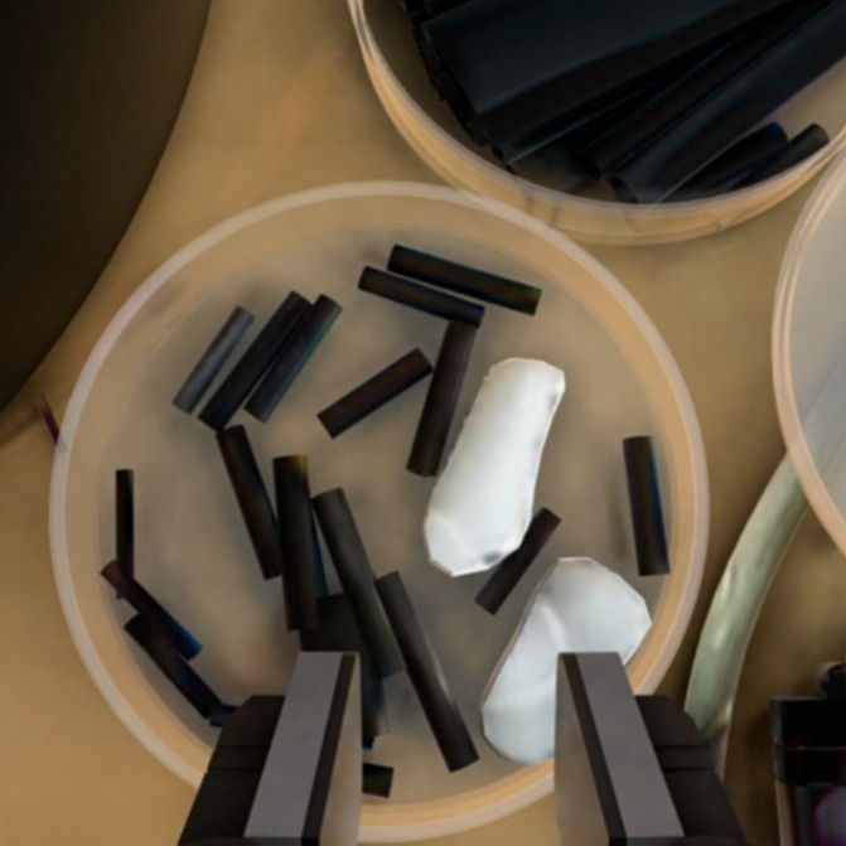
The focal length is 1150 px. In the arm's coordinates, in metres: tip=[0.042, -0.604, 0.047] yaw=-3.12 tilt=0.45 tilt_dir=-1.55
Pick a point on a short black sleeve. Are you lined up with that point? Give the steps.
Short black sleeve: at (656, 554)
Going straight down, the gripper lands at: (457, 727)
Gap right in the image ≈ 0.030 m
Gap up in the image ≈ 0.024 m
Image right, in the arm's axes = (cos(yaw), sin(yaw)) = (cos(-3.12), sin(-3.12)) = (-1.000, -0.022)
Image up, in the arm's axes = (-sin(yaw), cos(yaw)) = (0.022, -1.000)
Move = gap right · image right + gap up · image up = 0.030 · (-1.000, -0.022) + 0.024 · (0.022, -1.000) = (-0.029, -0.025) m
Goal = tip + move = (0.042, -0.604) + (-0.029, -0.025) = (0.013, -0.629) m
Distance to move = √((-0.029)² + (-0.025)²) = 0.038 m
Lined up (within 0.02 m)? 0.038 ≥ 0.02, so no
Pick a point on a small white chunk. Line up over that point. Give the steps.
Small white chunk: at (494, 497)
Going straight down, the gripper lands at: (457, 727)
Gap right in the image ≈ 0.006 m
Gap up in the image ≈ 0.033 m
Image right, in the arm's axes = (cos(yaw), sin(yaw)) = (cos(-3.12), sin(-3.12)) = (-1.000, -0.022)
Image up, in the arm's axes = (-sin(yaw), cos(yaw)) = (0.022, -1.000)
Move = gap right · image right + gap up · image up = 0.006 · (-1.000, -0.022) + 0.033 · (0.022, -1.000) = (-0.005, -0.033) m
Goal = tip + move = (0.042, -0.604) + (-0.005, -0.033) = (0.037, -0.637) m
Distance to move = √((-0.005)² + (-0.033)²) = 0.033 m
Already lined up (within 0.02 m)? 0.033 ≥ 0.02, so no
